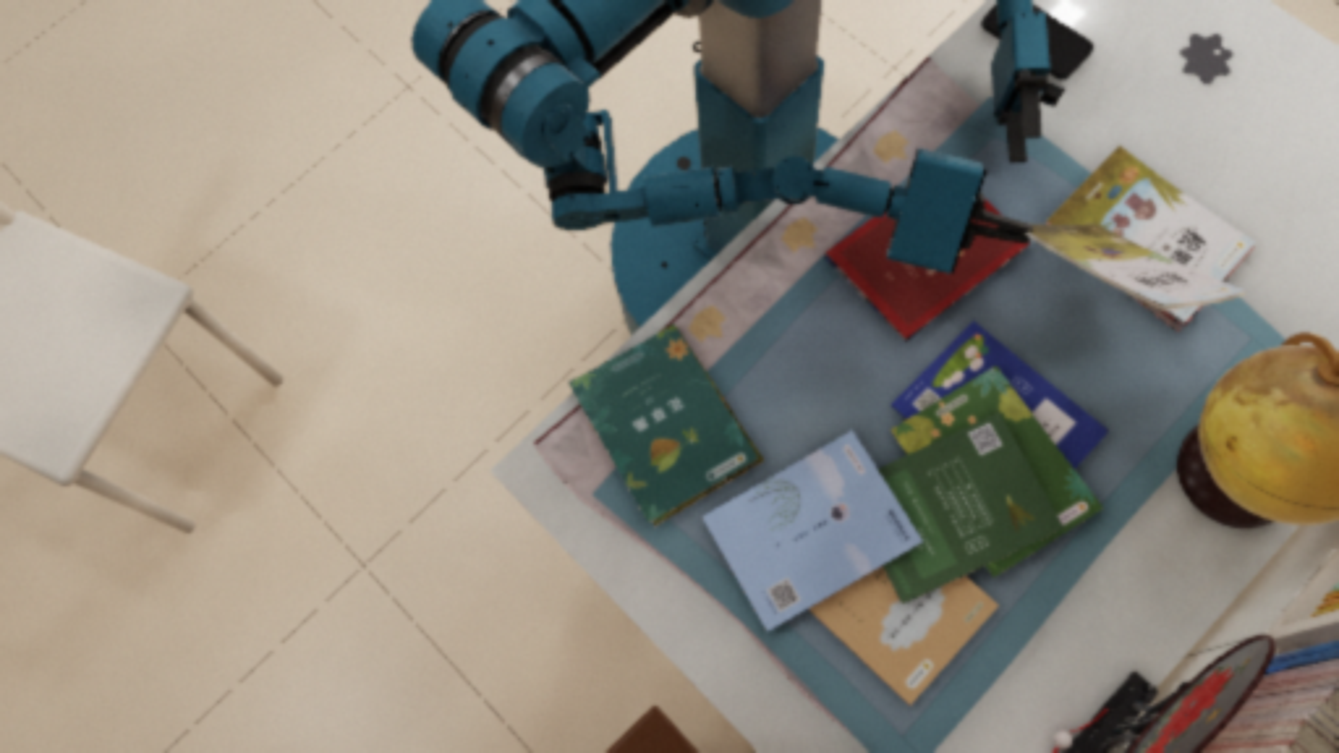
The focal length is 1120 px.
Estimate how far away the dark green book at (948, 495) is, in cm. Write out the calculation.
Real size ≈ 16.7 cm
Edges: (926, 447), (982, 567)
Size in pixels = √((982 − 926)² + (567 − 447)²) = 132 px
Depth = focal length × real size ÷ size in pixels = 1120 × 16.7 ÷ 132 = 141.7 cm
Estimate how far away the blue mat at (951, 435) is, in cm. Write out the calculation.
Real size ≈ 63.0 cm
Edges: (741, 251), (1095, 561)
Size in pixels = √((1095 − 741)² + (561 − 251)²) = 471 px
Depth = focal length × real size ÷ size in pixels = 1120 × 63.0 ÷ 471 = 149.8 cm
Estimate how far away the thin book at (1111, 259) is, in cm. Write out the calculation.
Real size ≈ 23.3 cm
Edges: (1033, 225), (1209, 303)
Size in pixels = √((1209 − 1033)² + (303 − 225)²) = 193 px
Depth = focal length × real size ÷ size in pixels = 1120 × 23.3 ÷ 193 = 135.2 cm
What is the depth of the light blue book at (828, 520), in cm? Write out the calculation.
Real size ≈ 22.7 cm
Edges: (735, 574), (887, 486)
Size in pixels = √((887 − 735)² + (574 − 486)²) = 176 px
Depth = focal length × real size ÷ size in pixels = 1120 × 22.7 ÷ 176 = 144.5 cm
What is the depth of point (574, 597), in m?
2.21
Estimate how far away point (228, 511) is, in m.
2.32
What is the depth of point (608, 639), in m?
2.18
